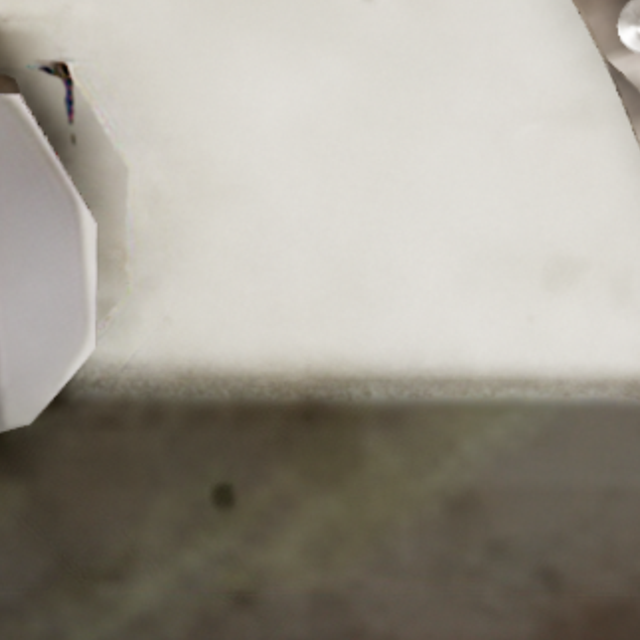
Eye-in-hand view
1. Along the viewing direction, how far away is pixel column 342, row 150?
Approximately 29.4 centimetres.
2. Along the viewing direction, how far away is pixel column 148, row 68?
Approximately 29.1 centimetres.
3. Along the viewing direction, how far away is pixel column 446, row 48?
Approximately 28.6 centimetres.
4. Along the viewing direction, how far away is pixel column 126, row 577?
Approximately 32.9 centimetres.
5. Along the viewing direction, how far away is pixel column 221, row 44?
Approximately 28.8 centimetres.
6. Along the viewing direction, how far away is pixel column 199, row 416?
Approximately 31.5 centimetres.
